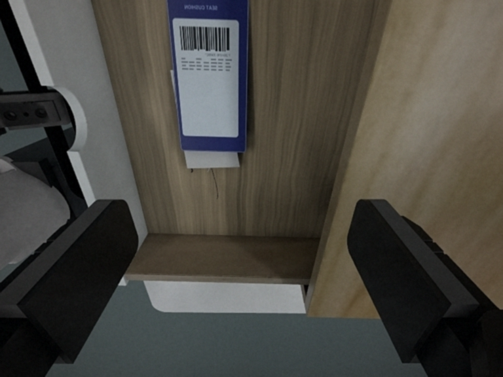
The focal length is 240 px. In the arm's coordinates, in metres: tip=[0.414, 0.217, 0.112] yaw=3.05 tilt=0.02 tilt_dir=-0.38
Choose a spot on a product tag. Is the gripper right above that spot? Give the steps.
Product tag: pixel (211, 35)
Going straight down, the gripper lands at: (250, 117)
Gap right in the picture ≈ -0.027 m
Gap up in the picture ≈ 0.059 m
Picture right, in the arm's axes = (cos(yaw), sin(yaw)) = (cos(3.05), sin(3.05)) = (-0.996, 0.091)
Picture up, in the arm's axes = (-sin(yaw), cos(yaw)) = (-0.091, -0.996)
Move = gap right · picture right + gap up · picture up = -0.027 · (-0.996, 0.091) + 0.059 · (-0.091, -0.996) = (0.022, -0.061) m
Target = tip + move = (0.414, 0.217) + (0.022, -0.061) = (0.436, 0.156) m
Length of the move = √(0.022² + (-0.061)²) = 0.065 m
Lined up (within 0.02 m)? 0.065 ≥ 0.02, so no
